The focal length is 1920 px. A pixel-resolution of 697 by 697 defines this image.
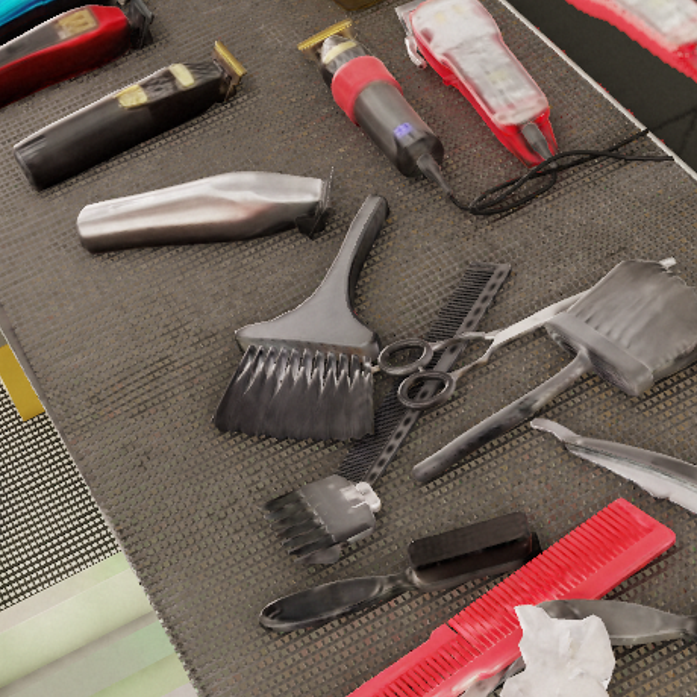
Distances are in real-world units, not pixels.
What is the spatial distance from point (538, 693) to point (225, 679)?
17.0cm

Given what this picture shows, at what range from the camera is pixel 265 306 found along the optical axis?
1.13m

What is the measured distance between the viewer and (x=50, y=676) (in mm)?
1076

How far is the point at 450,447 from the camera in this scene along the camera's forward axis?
0.99 m

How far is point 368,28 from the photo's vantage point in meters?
1.32

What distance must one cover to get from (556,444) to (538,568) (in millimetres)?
92

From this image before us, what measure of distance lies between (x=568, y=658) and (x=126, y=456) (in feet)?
1.03

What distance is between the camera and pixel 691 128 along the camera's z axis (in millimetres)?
1096

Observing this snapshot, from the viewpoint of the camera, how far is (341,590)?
94.5cm

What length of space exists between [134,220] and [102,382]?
115 mm

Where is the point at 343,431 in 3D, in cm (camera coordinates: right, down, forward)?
(-0.3, 4.4, 102.3)

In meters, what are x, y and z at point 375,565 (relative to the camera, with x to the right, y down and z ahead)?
(0.013, 0.109, 0.961)

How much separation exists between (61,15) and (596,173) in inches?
16.27

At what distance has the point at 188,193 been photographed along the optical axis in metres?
1.17

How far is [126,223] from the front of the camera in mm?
1175

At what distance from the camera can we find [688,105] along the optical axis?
1.09m

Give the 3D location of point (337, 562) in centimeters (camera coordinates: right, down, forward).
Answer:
(-0.6, 10.8, 96.7)
